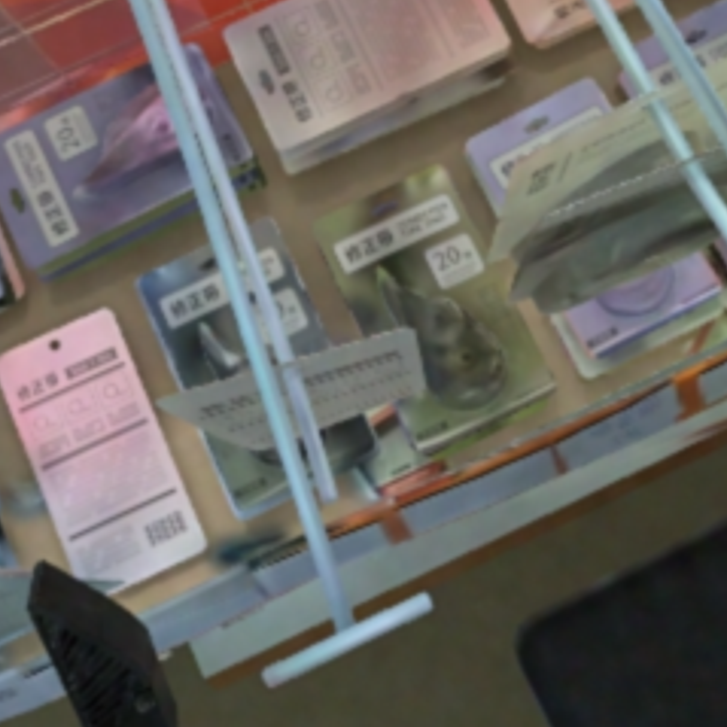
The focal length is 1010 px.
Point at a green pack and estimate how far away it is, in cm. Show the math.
Pixel: (442, 302)
Opposite edges: (378, 192), (489, 422)
Span in pixels = √((489 − 378)² + (422 − 192)²) = 255 px
Actual span ≈ 14.9 cm
Distance = focal length × actual span ÷ span in pixels = 1010 × 14.9 ÷ 255 = 59.0 cm
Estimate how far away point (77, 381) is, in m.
0.62
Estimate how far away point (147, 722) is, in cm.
32.8
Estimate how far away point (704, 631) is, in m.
1.22
